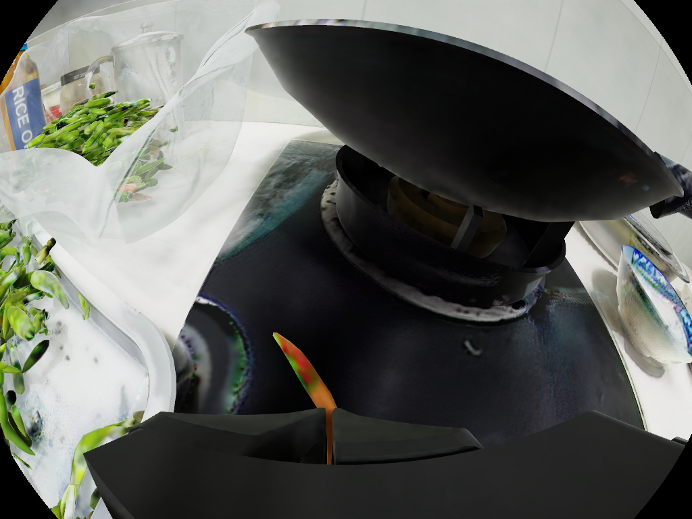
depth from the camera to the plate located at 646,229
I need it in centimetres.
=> It's roughly 18.7 cm from the lens.
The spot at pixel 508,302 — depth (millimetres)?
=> Maybe 150 mm.
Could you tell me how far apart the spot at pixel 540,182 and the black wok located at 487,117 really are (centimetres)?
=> Estimated: 3.1 cm.
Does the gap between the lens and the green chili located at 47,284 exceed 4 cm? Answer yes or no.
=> Yes.
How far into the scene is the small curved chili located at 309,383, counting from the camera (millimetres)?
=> The camera is 100 mm from the small curved chili located at 309,383.
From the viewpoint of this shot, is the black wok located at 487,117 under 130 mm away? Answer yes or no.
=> Yes.
